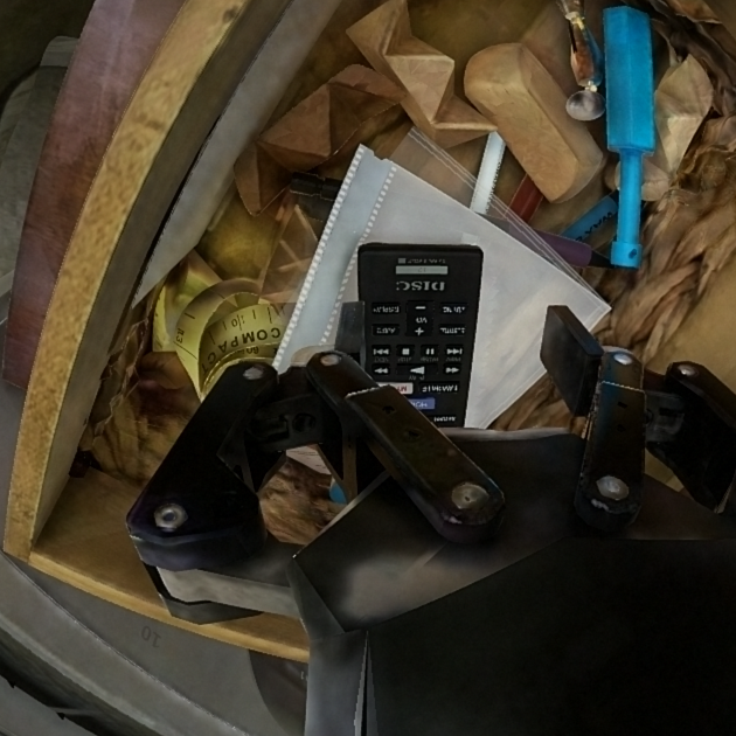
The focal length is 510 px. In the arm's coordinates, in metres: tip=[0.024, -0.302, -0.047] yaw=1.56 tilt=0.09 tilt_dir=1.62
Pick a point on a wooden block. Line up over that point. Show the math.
Wooden block: at (520, 76)
Spot straight below the gripper: (446, 310)
Error right in the picture ≈ 0.026 m
Error up in the picture ≈ 0.086 m
Picture right, in the arm's axes = (cos(yaw), sin(yaw)) = (cos(1.56), sin(1.56)) = (0.011, 1.000)
Picture up, in the arm's axes = (-sin(yaw), cos(yaw)) = (-1.000, 0.011)
Move = error right * picture right + error up * picture up = 0.026 * (0.011, 1.000) + 0.086 * (-1.000, 0.011) = (-0.086, 0.027) m
New position = tip + move = (0.024, -0.302) + (-0.086, 0.027) = (-0.062, -0.275) m
Length of the move = sqrt((-0.086)^2 + 0.027^2) = 0.090 m
Already lined up (within 0.02 m)? 0.090 >= 0.02, so no
